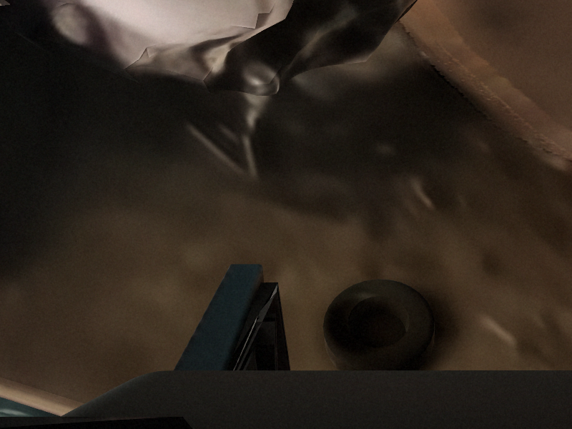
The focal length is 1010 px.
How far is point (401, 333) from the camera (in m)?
0.253
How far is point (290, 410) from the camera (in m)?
0.025
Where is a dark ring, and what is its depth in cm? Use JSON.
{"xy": [385, 329], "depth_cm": 25.3}
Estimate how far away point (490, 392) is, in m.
0.028
